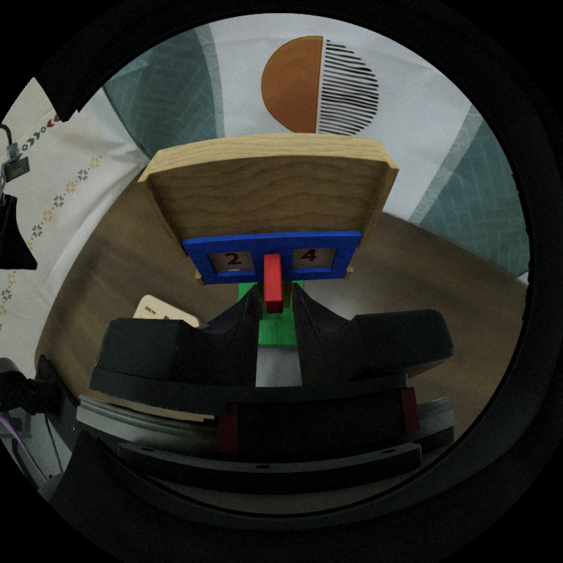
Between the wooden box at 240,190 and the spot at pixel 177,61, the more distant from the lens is the spot at pixel 177,61.
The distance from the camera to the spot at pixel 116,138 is 0.31 metres.
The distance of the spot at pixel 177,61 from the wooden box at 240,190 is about 0.34 metres.
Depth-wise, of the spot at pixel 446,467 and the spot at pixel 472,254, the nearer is the spot at pixel 446,467.
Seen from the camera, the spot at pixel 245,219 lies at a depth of 0.09 metres.
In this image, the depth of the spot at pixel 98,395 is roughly 0.24 metres.
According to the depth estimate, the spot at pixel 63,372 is 0.26 metres from the camera.
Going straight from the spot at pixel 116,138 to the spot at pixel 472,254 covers 0.73 metres.
